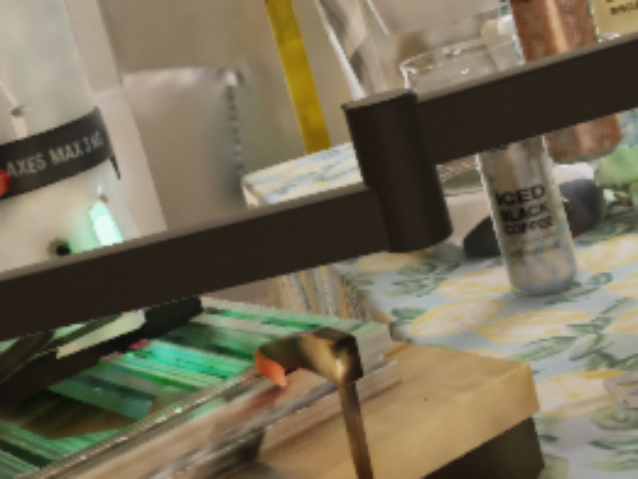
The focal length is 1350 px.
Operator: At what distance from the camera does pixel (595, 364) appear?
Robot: roughly 95.6 cm
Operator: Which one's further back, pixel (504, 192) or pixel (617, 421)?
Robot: pixel (504, 192)
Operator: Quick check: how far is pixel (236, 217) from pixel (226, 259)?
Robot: roughly 1.6 cm
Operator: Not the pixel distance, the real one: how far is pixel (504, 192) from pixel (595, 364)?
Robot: roughly 19.7 cm
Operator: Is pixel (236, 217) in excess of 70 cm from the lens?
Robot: no
